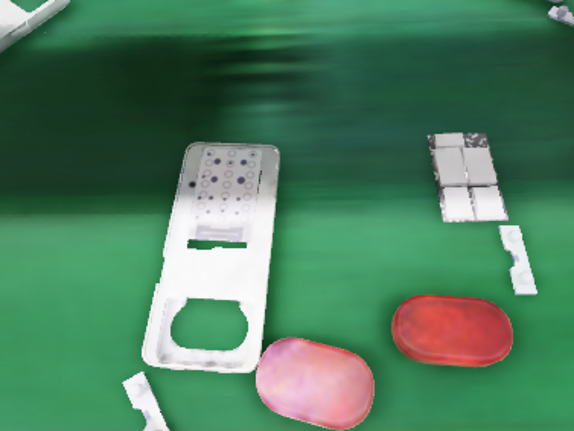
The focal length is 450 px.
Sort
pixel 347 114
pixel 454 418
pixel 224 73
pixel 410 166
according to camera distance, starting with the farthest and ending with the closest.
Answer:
pixel 224 73, pixel 347 114, pixel 410 166, pixel 454 418

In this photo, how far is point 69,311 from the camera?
253 mm

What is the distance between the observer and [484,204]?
10.37 inches

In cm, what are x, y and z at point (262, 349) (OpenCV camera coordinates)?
(-1.3, 7.1, 23.8)

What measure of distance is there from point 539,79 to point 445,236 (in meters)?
0.15

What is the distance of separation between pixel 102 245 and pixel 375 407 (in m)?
0.18

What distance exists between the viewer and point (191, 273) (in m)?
0.25

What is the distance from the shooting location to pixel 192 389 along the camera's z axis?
231 mm

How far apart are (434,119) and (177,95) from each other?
0.594 ft

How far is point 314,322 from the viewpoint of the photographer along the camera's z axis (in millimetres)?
243

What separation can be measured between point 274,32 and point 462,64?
142 mm

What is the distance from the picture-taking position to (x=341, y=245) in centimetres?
26.2

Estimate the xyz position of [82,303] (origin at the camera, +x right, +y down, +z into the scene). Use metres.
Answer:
(-0.115, 0.050, 0.255)

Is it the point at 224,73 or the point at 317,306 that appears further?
the point at 224,73

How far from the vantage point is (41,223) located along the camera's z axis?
279mm

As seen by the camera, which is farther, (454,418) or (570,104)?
(570,104)

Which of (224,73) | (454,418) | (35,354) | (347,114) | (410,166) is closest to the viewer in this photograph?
(454,418)

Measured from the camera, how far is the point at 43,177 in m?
0.29

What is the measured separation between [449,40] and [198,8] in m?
0.20

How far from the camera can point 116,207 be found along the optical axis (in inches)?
11.08

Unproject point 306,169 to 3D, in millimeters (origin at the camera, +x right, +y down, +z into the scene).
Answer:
(13, -30, 287)

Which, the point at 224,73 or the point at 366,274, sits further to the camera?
the point at 224,73
